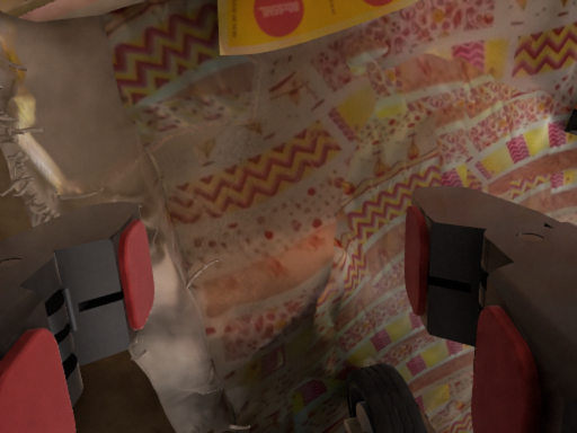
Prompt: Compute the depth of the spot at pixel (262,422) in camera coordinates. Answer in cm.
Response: It's roughly 49.9 centimeters from the lens.

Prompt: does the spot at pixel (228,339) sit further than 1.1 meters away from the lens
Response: No.

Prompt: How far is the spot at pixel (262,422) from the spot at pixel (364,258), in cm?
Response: About 21.6 centimeters, straight-line.

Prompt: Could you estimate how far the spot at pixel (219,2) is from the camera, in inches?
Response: It's 12.1 inches away.

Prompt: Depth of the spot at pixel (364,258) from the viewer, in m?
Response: Its depth is about 0.480 meters.

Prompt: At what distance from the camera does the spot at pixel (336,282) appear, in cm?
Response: 45.1 centimeters from the camera.

